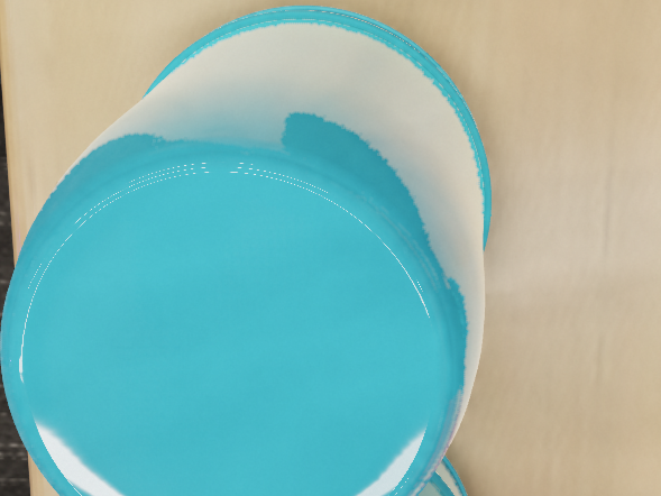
(1) How long would a straight line from point (441, 148) to the light blue cup @ (337, 328) be in millimetres? Number only.
Solution: 48
(2) Compare the depth of point (180, 20) and the light blue cup @ (337, 328). Which is farther?
Solution: point (180, 20)
(3) how far away is point (441, 148) from the camera in this shot
I need it in millimetres. Number only.
Solution: 167
(4) is point (295, 210) further away than 70 mm from cam
(Y/N)
Solution: Y
